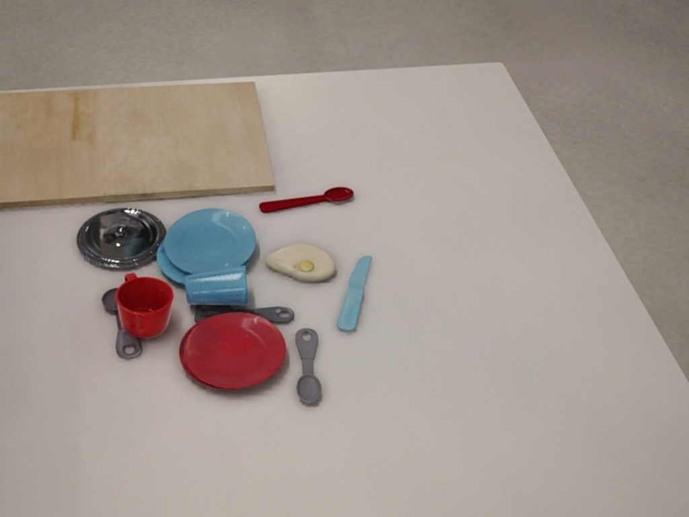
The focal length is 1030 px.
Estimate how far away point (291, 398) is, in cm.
98.3
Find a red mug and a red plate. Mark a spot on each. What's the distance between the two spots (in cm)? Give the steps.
Red mug: at (143, 317), depth ~ 99.5 cm
Red plate: at (239, 357), depth ~ 100.7 cm
Gap across the image ~ 10.0 cm
Depth gap = 100.7 - 99.5 = 1.2 cm
Straight-line distance = sqrt(gap across the image**2 + depth gap**2) = sqrt(10.0**2 + 1.2**2) = 10.1 cm
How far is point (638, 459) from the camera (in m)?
0.959
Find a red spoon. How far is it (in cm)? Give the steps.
Position in the image: (332, 194)
Opposite edges: (259, 206), (353, 191)
Apparent span = sqrt((353 - 259)**2 + (206 - 191)**2) = 95 px
Actual span ~ 11.4 cm
Distance from the camera = focal length * actual span / apparent span = 1030 * 11.4 / 95 = 123.6 cm
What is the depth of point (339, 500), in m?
0.903
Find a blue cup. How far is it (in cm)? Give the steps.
Position in the image: (221, 287)
Opposite edges: (185, 289), (246, 285)
Apparent span = sqrt((246 - 185)**2 + (289 - 285)**2) = 61 px
Actual span ~ 6.2 cm
Distance from the camera = focal length * actual span / apparent span = 1030 * 6.2 / 61 = 104.7 cm
